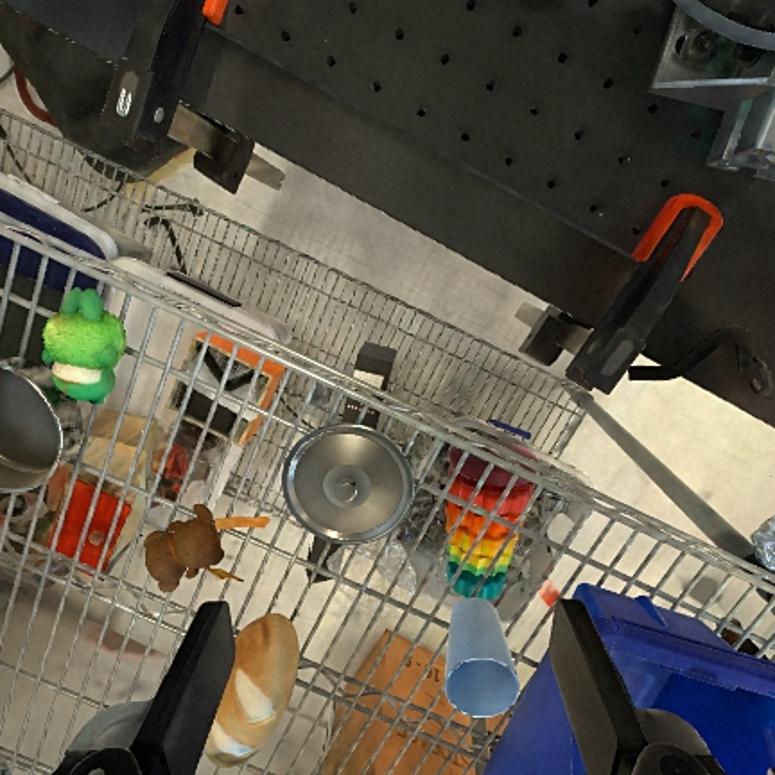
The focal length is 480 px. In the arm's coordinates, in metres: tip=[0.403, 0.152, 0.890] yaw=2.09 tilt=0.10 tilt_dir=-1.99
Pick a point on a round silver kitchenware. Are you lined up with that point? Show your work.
Round silver kitchenware: at (356, 461)
Where the gripper would land: (423, 301)
Offset right in the image ≈ -0.040 m
Offset up in the image ≈ -0.050 m
Image right, in the arm's axes = (cos(yaw), sin(yaw)) = (cos(2.09), sin(2.09)) = (-0.496, 0.868)
Image up, in the arm's axes = (-sin(yaw), cos(yaw)) = (-0.868, -0.496)
Move = offset right × image right + offset up × image up = -0.040 × (-0.496, 0.868) + (-0.050) × (-0.868, -0.496) = (0.063, -0.010) m
Target = tip + move = (0.403, 0.152) + (0.063, -0.010) = (0.466, 0.142) m
Length of the move = √(0.063² + (-0.010)²) = 0.064 m
Lined up (within 0.02 m)? 0.064 ≥ 0.02, so no
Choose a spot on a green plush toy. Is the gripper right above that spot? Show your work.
Green plush toy: at (85, 352)
Where the gripper would land: (423, 301)
Offset right in the image ≈ -0.211 m
Offset up in the image ≈ 0.033 m (as if seen from straight overhead; perspective puts the point's pixel below the landing spot)
Image right, in the arm's axes = (cos(yaw), sin(yaw)) = (cos(2.09), sin(2.09)) = (-0.496, 0.868)
Image up, in the arm's axes = (-sin(yaw), cos(yaw)) = (-0.868, -0.496)
Move = offset right × image right + offset up × image up = -0.211 × (-0.496, 0.868) + 0.033 × (-0.868, -0.496) = (0.076, -0.200) m
Target = tip + move = (0.403, 0.152) + (0.076, -0.200) = (0.479, -0.048) m
Length of the move = √(0.076² + (-0.200)²) = 0.214 m
Lined up (within 0.02 m)? 0.214 ≥ 0.02, so no
